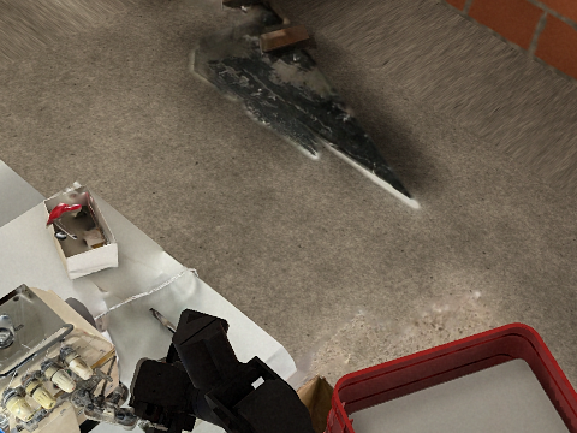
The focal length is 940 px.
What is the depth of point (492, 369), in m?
1.44
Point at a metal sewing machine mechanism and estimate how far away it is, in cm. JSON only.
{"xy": [102, 409], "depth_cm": 119.3}
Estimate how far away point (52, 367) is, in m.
1.16
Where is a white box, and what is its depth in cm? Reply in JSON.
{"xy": [90, 250], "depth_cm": 145.5}
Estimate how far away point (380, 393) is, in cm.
145.7
